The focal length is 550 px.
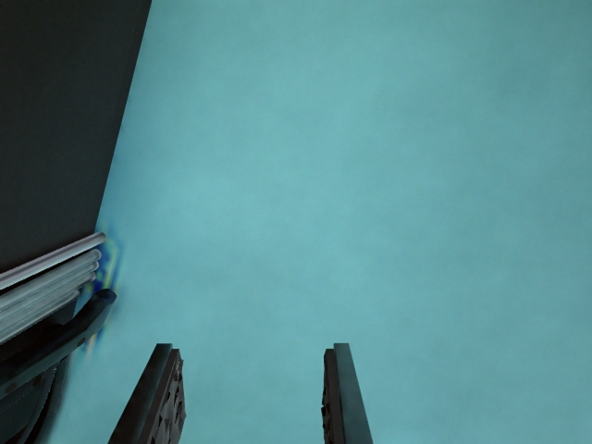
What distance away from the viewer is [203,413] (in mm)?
508

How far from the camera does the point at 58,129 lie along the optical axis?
1.252 ft

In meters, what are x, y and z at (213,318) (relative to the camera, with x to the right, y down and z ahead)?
(-0.072, 0.084, 0.480)

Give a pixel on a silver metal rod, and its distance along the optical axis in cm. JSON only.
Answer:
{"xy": [67, 251], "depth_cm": 44.4}

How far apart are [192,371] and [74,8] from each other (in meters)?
0.314

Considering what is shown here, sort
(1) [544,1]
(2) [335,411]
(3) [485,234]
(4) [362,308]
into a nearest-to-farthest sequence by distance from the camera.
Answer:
(2) [335,411]
(1) [544,1]
(3) [485,234]
(4) [362,308]

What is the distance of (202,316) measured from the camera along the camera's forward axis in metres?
0.482

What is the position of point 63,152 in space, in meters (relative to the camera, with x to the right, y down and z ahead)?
(-0.168, -0.050, 0.397)

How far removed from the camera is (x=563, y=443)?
1.375 ft

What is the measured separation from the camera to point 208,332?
0.484 metres

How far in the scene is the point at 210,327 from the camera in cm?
48.3

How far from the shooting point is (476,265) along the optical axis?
40.4 centimetres

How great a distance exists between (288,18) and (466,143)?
0.513 feet

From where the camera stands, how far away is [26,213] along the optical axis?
387 mm

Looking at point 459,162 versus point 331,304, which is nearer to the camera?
point 459,162

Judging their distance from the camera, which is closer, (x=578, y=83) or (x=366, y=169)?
(x=578, y=83)

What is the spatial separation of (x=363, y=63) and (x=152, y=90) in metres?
0.171

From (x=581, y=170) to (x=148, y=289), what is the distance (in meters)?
0.359
